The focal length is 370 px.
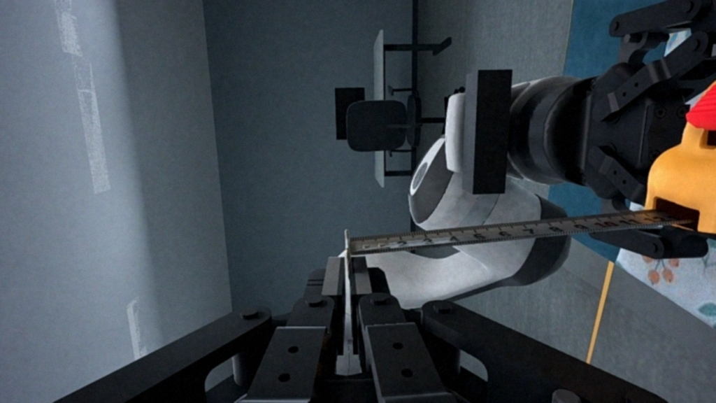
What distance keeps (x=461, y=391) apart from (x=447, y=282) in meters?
0.40

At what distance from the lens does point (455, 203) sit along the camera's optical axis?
14.21 inches

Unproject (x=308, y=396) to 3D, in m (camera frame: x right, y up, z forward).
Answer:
(-0.009, -0.036, 0.068)

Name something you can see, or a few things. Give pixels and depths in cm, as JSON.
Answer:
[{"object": "yellow tape measure", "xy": [675, 202], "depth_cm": 14.3}]

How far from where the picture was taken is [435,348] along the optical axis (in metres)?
0.10

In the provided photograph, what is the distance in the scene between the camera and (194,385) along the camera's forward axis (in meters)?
0.09

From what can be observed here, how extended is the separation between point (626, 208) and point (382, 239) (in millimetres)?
183

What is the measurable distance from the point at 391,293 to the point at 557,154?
31.9cm

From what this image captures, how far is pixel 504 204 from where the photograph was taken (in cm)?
36.7

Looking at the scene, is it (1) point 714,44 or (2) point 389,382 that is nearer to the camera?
(2) point 389,382

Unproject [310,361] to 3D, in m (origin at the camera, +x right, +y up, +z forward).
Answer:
(-0.010, -0.033, 0.077)

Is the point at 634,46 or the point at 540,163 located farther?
the point at 540,163

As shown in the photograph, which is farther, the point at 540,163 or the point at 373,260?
the point at 373,260

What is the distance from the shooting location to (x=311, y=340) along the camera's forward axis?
0.09 meters

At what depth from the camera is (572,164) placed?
25.6 cm

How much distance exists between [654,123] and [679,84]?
2.1cm

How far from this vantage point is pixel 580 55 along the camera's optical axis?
665 mm

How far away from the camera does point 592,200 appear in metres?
0.65
